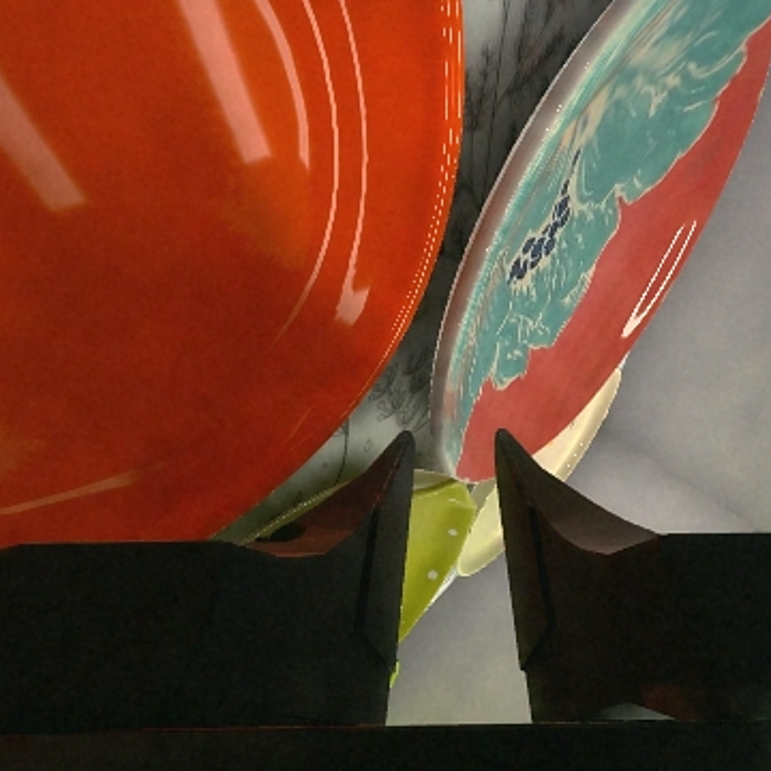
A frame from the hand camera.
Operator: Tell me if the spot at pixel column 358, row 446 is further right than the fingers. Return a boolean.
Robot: False
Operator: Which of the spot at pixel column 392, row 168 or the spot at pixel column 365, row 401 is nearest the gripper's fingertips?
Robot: The spot at pixel column 365, row 401
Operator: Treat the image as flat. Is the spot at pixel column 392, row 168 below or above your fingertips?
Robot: Above
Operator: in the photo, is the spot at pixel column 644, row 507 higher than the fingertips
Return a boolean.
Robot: False
